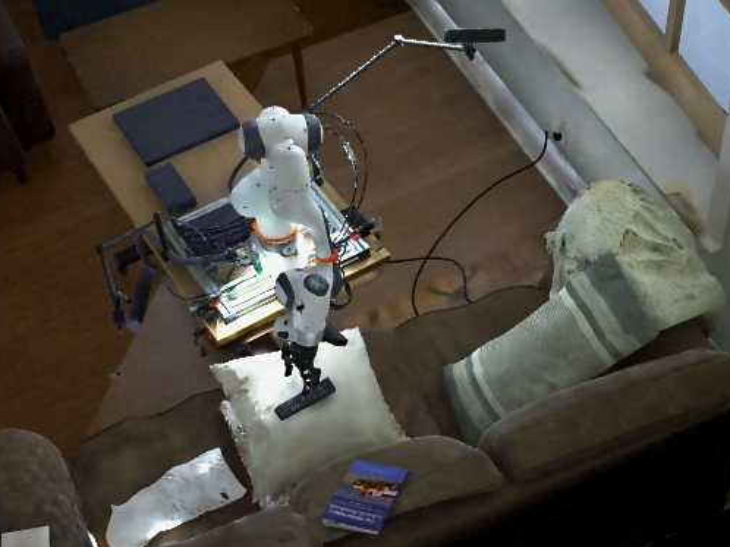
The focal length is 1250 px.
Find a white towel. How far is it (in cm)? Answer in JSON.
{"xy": [161, 511], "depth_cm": 363.8}
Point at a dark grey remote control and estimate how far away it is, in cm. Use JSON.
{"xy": [285, 409], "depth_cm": 346.6}
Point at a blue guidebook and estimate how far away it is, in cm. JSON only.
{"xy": [383, 484], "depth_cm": 320.1}
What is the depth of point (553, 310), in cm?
365.1
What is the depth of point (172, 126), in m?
4.289
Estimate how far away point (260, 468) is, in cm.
343.8
